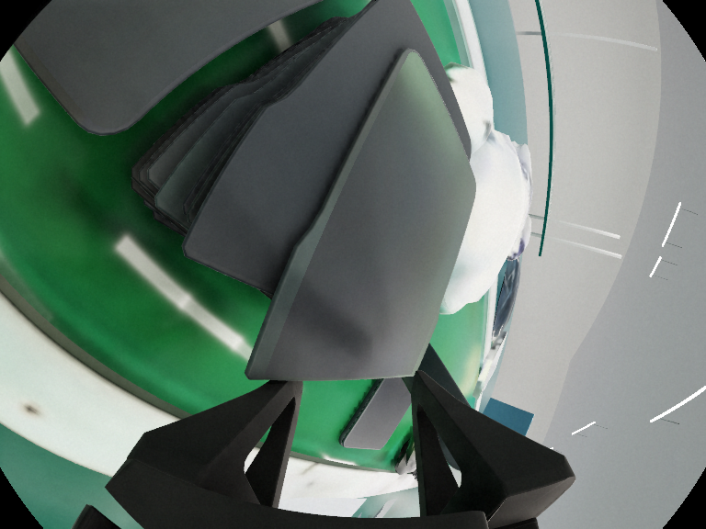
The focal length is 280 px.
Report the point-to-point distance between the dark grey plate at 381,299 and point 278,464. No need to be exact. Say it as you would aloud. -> three inches
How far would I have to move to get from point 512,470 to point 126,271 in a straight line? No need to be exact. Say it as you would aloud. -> five inches
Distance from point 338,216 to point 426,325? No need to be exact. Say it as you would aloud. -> four inches
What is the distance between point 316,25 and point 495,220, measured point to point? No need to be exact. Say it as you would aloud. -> nine inches
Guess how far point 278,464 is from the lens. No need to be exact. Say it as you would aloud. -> three inches
